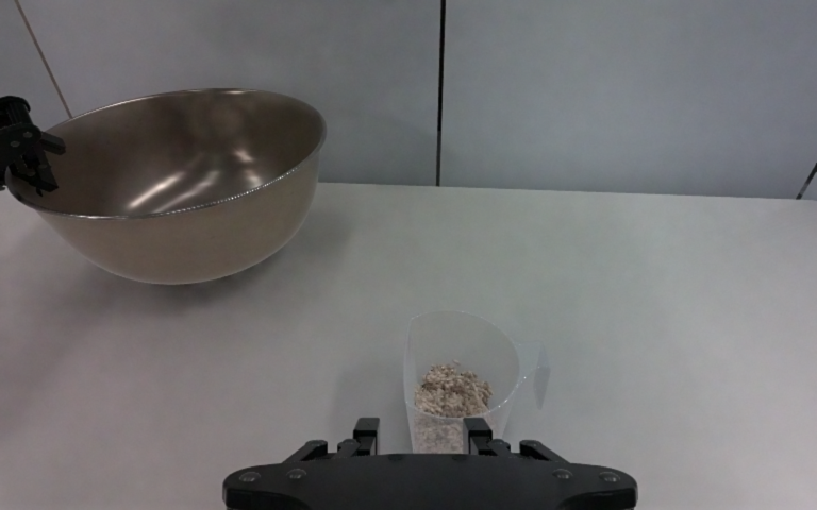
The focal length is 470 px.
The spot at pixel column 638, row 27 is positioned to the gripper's right.
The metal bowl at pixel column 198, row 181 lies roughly 38.3 cm from the fingertips.
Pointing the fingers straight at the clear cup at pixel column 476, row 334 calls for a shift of 3.4 cm to the right and 3.3 cm up.
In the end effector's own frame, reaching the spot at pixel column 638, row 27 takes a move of 20.1 cm to the right, 29.6 cm up and 22.5 cm forward.
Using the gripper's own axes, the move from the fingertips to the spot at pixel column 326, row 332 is 6.7 cm to the left, 2.9 cm up and 18.5 cm forward.
